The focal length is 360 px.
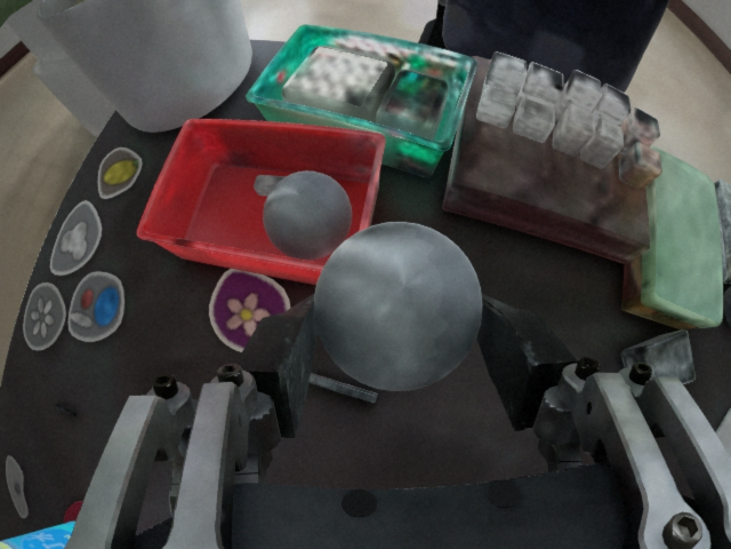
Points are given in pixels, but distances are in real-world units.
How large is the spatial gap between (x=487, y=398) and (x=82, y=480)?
0.33 metres

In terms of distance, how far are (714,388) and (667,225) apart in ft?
0.53

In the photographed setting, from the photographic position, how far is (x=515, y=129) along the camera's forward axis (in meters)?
0.22

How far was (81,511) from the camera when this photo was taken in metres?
0.03

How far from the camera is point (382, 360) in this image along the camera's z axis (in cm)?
9.7

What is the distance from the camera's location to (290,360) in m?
0.08

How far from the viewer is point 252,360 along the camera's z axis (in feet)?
0.26

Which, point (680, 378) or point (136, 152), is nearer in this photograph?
point (680, 378)

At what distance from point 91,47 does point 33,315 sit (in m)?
0.24

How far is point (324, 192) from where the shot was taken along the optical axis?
0.650 ft

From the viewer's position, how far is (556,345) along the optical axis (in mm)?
80

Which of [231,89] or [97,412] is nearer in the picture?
[97,412]

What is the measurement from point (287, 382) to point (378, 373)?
32 mm

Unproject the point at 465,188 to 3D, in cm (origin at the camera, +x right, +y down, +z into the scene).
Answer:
(6.3, -5.4, 21.7)

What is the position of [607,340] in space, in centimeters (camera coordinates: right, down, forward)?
(17.8, 4.8, 22.3)

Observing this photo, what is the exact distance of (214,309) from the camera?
236mm

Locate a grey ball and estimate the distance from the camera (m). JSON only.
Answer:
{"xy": [304, 224], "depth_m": 0.195}

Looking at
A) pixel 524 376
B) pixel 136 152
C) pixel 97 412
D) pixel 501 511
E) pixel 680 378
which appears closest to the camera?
pixel 501 511
